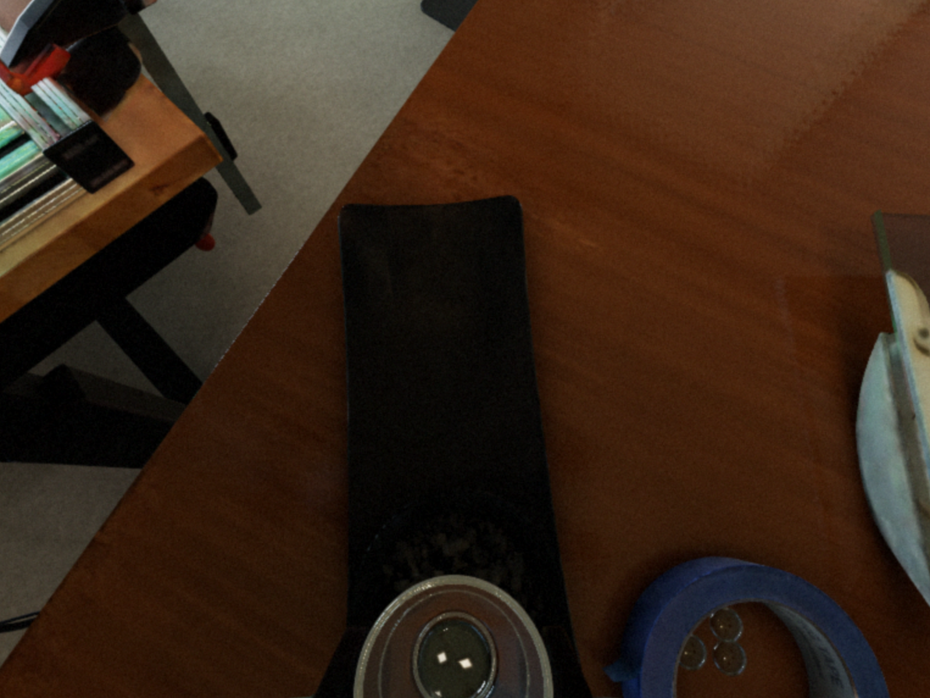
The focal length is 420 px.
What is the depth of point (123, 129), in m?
0.327
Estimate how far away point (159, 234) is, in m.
0.366
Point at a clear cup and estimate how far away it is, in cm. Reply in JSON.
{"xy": [425, 682], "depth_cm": 15.4}
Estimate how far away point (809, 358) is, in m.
0.247
